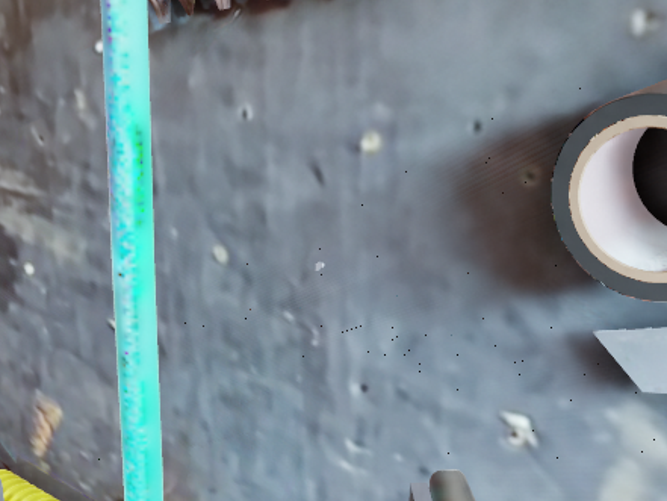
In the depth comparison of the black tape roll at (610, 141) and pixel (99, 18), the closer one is the black tape roll at (610, 141).
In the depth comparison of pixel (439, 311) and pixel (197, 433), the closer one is pixel (439, 311).
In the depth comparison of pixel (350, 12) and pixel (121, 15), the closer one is pixel (121, 15).
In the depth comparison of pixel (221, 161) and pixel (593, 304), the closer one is pixel (593, 304).
